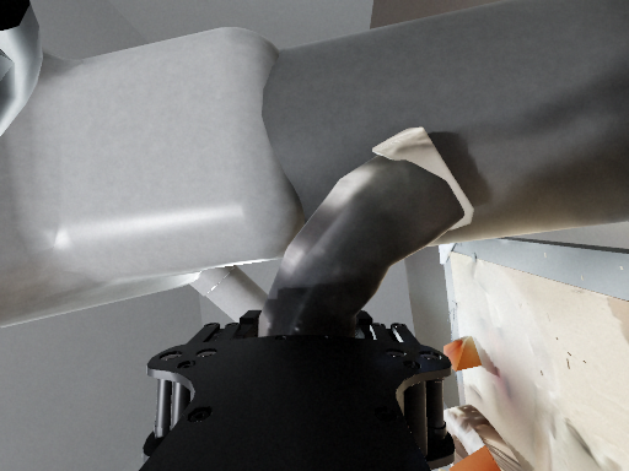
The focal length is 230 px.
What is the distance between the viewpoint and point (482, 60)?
119mm

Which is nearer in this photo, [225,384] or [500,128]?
[225,384]

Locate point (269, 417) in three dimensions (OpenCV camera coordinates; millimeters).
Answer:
(-9, 35, 45)

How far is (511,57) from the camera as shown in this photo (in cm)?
11.7

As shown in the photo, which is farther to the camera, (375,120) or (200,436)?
(375,120)

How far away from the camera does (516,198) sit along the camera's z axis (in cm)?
13.7

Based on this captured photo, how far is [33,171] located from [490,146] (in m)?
0.249

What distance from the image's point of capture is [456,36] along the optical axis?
0.410ft

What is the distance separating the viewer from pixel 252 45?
0.433ft

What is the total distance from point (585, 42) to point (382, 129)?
0.340ft

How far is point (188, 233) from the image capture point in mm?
128

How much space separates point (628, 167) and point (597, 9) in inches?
3.23

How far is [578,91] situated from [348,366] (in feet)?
0.548

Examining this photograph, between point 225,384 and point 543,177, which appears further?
point 543,177

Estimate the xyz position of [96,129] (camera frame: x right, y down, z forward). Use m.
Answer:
(-0.123, -0.060, 0.132)

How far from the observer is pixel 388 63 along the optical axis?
0.125m

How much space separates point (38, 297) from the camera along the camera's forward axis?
0.139 m
